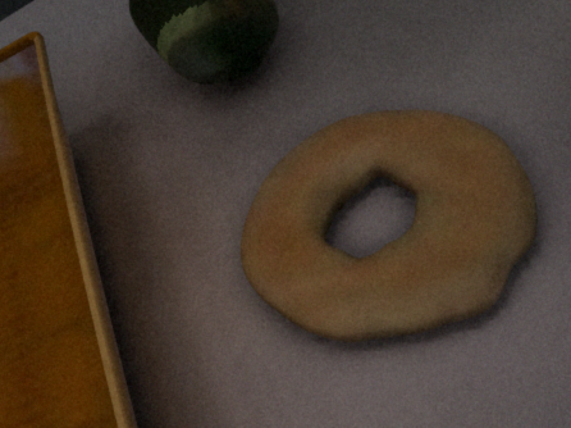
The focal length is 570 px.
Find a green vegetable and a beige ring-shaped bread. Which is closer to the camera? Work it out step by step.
Green vegetable: at (196, 22), depth ≈ 24.4 cm
Beige ring-shaped bread: at (284, 268), depth ≈ 20.8 cm
Depths: 20.8 < 24.4
Answer: beige ring-shaped bread
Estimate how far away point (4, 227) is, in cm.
27.7
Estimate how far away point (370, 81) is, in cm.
26.3
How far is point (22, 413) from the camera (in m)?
0.223
